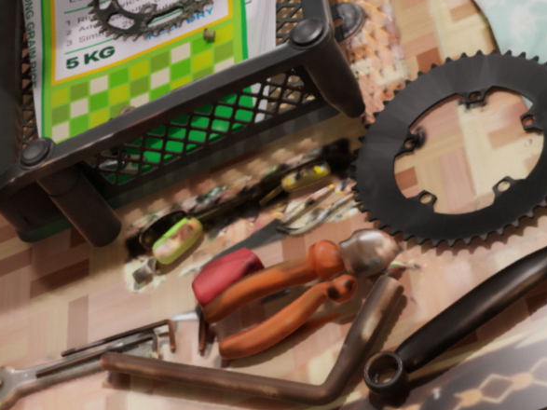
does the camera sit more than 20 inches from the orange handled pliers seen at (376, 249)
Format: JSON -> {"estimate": true}
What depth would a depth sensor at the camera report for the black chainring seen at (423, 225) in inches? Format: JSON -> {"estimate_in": 39.4}
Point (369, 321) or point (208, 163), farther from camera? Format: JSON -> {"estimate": "point (208, 163)"}
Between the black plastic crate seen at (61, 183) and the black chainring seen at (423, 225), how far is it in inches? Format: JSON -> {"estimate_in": 11.7}
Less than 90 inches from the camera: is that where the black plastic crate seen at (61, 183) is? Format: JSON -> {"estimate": true}
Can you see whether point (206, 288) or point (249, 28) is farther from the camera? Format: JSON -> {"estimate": "point (249, 28)"}
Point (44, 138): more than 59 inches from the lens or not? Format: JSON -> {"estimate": false}
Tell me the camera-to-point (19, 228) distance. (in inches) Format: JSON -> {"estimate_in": 46.2}
